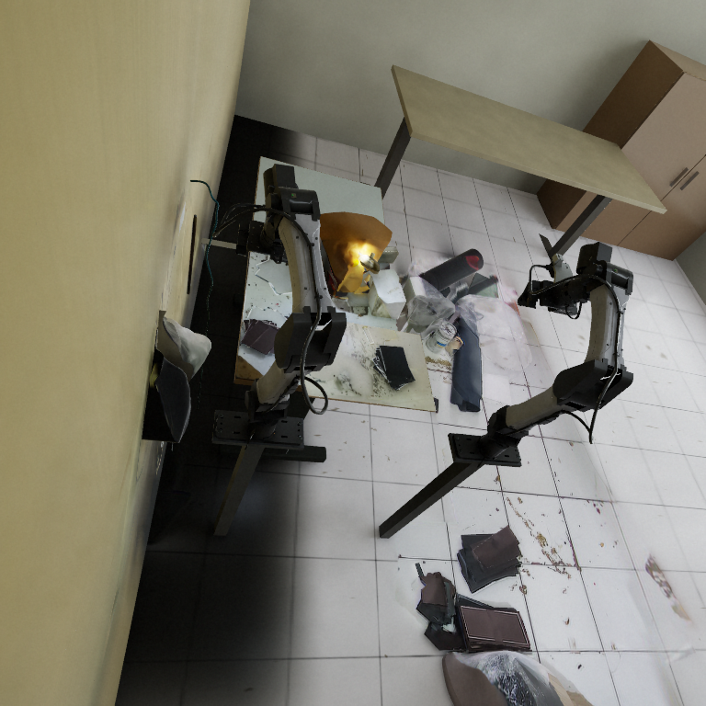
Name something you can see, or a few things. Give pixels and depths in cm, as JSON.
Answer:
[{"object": "dark fabric roll", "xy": [469, 372], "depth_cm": 244.0}, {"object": "black bag", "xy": [170, 395], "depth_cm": 88.9}, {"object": "black rectangular panels", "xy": [392, 357], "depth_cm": 138.8}]

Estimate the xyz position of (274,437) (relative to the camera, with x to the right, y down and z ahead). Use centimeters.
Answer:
(-18.2, 19.5, 111.5)

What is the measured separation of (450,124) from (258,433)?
2.01m

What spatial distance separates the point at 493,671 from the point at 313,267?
1.49 m

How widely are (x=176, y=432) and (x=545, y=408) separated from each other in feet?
2.59

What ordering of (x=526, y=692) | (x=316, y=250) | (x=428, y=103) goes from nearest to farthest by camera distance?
1. (x=316, y=250)
2. (x=526, y=692)
3. (x=428, y=103)

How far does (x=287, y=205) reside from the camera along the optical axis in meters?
0.80

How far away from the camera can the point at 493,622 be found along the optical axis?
1.76 metres

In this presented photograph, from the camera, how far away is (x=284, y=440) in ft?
3.67

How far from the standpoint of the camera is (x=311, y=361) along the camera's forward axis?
815mm

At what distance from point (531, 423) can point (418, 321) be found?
112.2 centimetres

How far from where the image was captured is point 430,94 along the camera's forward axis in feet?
8.42

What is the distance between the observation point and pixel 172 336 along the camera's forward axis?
34.90 inches

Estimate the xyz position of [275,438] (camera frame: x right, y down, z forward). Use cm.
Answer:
(-18.0, 19.7, 111.4)

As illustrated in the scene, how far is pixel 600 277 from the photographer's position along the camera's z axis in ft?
3.34

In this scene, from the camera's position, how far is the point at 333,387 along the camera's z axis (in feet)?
4.17

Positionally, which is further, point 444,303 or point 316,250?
point 444,303

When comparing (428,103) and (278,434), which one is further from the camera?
(428,103)
